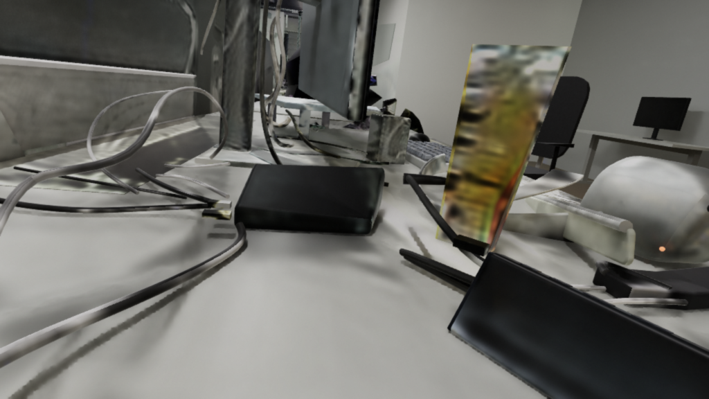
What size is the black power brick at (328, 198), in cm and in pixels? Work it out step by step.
True size ≈ 12.7 cm
Endpoints: (241, 194), (381, 201)
Apparent size = sqrt((381 - 241)^2 + (201 - 194)^2) = 140 px
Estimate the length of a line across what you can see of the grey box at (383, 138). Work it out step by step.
True size ≈ 7.8 cm
Endpoints: (368, 136), (407, 141)
Apparent size = sqrt((407 - 368)^2 + (141 - 136)^2) = 39 px
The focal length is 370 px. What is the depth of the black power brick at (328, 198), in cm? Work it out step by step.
Distance from the camera = focal length * true size / apparent size = 370 * 12.7 / 140 = 33.6 cm
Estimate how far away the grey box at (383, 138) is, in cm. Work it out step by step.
Distance from the camera = focal length * true size / apparent size = 370 * 7.8 / 39 = 74.0 cm
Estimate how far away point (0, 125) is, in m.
0.410
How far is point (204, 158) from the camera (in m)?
0.525
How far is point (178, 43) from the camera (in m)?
0.941
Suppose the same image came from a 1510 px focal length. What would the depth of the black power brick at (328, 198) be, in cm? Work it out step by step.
Distance from the camera = focal length * true size / apparent size = 1510 * 12.7 / 140 = 137.0 cm
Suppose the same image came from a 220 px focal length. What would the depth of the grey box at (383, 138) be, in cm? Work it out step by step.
Distance from the camera = focal length * true size / apparent size = 220 * 7.8 / 39 = 44.0 cm
